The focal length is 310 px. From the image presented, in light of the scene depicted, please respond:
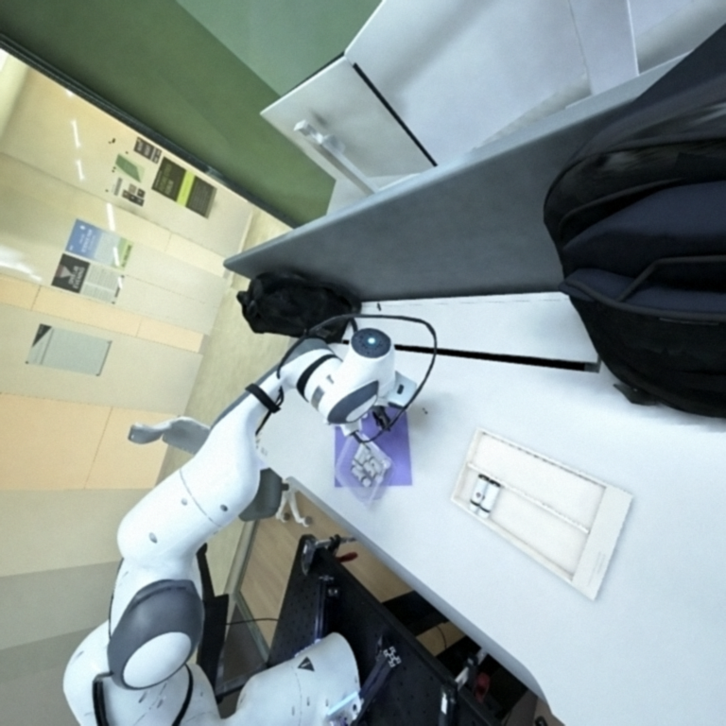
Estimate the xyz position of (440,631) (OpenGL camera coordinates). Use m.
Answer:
(0.340, -1.174, -1.342)

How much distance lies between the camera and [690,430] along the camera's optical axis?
0.487 metres

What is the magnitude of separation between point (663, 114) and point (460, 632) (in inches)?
67.82

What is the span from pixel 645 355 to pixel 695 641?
1.338 feet

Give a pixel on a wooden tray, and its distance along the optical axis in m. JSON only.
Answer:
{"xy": [536, 493], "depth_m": 0.614}

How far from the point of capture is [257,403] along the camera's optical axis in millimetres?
525

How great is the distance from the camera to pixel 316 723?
629mm

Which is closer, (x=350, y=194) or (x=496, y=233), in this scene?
(x=496, y=233)

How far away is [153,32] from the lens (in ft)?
4.055

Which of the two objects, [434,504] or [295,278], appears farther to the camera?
[295,278]

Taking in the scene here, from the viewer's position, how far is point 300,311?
1038 mm

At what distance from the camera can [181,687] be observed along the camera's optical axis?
0.473 metres

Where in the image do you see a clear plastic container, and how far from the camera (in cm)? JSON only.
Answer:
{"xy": [354, 469], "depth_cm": 90.4}

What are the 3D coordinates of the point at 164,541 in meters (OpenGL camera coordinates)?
(-0.256, -0.230, -0.397)

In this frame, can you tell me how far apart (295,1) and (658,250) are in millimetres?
1940

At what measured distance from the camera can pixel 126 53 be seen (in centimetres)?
136.7

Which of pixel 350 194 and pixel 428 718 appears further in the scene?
pixel 350 194

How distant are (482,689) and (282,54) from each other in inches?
88.25

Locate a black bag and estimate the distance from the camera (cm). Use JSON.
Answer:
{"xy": [306, 300], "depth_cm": 102.7}

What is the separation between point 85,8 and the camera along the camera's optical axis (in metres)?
1.213
